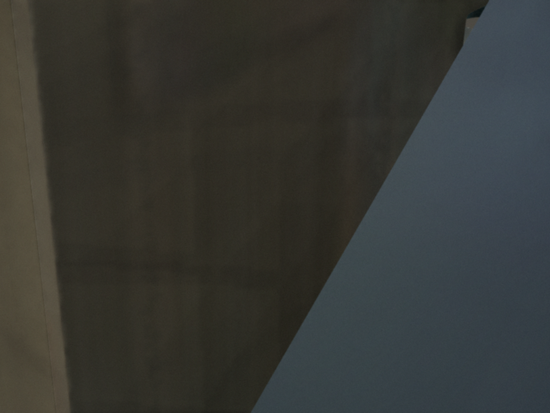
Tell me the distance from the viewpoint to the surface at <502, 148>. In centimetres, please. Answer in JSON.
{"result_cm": 27.5}

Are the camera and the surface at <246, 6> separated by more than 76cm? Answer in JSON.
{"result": false}

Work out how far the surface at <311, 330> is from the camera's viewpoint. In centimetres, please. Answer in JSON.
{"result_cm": 23.7}

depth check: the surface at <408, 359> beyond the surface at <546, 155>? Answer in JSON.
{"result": false}

